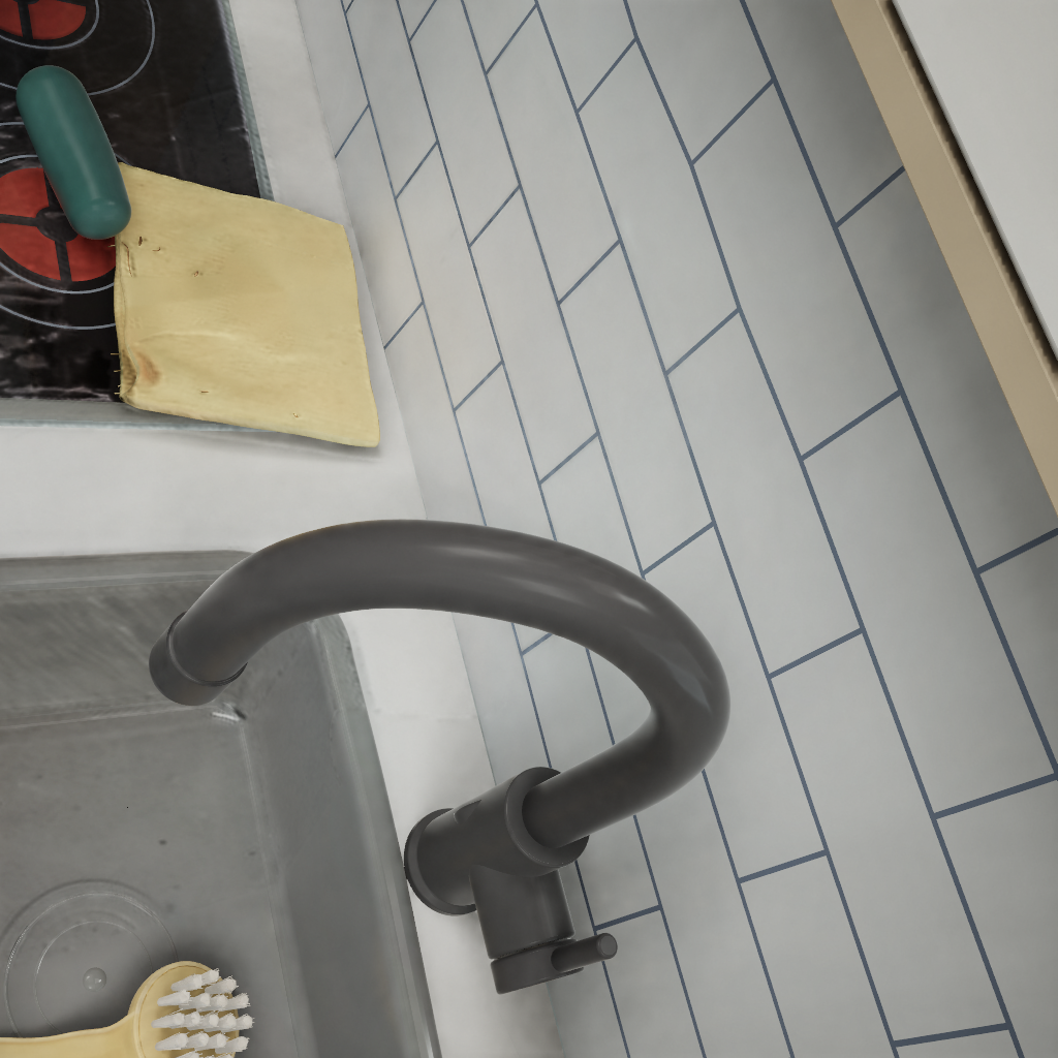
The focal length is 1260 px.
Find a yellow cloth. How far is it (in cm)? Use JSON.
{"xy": [211, 290], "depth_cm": 48.3}
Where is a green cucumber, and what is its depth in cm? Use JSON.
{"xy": [74, 170], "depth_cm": 45.3}
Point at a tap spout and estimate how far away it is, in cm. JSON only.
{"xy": [583, 592], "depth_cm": 27.6}
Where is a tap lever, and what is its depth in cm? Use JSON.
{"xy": [512, 978], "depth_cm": 39.1}
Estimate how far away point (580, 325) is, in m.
0.422
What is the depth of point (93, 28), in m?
0.516
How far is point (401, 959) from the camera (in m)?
0.414
